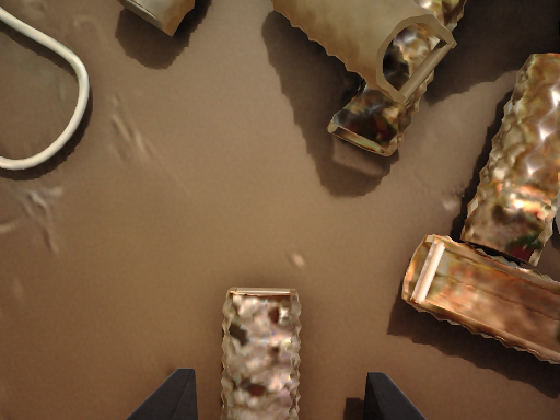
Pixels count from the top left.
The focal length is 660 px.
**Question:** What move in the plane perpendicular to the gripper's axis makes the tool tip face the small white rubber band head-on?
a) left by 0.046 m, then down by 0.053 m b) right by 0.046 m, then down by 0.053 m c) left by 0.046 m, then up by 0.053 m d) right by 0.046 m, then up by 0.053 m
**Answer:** c

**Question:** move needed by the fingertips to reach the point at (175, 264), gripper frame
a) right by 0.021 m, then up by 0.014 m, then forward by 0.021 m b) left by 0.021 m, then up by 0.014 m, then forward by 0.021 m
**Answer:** b

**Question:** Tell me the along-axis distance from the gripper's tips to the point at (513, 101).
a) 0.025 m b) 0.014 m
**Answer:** a

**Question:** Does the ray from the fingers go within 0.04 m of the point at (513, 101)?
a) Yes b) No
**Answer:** b

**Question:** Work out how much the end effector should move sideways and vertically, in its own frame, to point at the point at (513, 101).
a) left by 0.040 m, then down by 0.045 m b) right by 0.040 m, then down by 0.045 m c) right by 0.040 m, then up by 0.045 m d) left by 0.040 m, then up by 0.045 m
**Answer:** c

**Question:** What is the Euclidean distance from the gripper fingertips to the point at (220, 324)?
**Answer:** 0.020 m

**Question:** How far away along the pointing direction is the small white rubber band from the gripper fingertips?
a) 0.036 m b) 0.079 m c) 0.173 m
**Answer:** a

